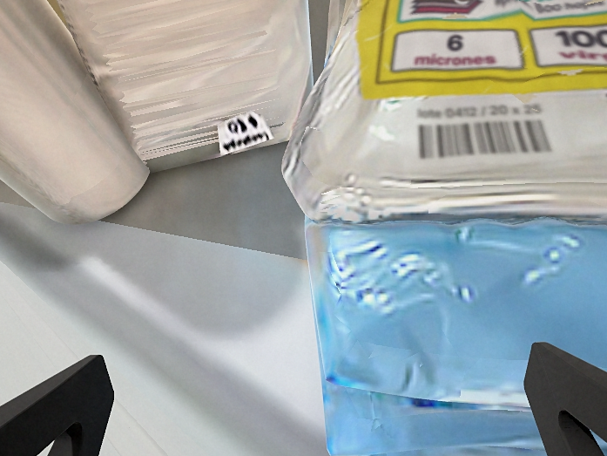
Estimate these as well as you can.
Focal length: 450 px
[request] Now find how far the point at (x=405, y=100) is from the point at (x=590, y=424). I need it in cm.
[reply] 13.9
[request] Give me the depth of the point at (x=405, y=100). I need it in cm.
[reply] 18.9
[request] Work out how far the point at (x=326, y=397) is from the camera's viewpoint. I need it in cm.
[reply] 18.6
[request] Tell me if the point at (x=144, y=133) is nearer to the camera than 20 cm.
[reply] Nope.
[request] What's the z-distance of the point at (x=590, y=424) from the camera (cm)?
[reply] 8.3
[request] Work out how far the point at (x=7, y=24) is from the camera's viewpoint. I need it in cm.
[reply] 21.7
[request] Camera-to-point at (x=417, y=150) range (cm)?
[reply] 17.7
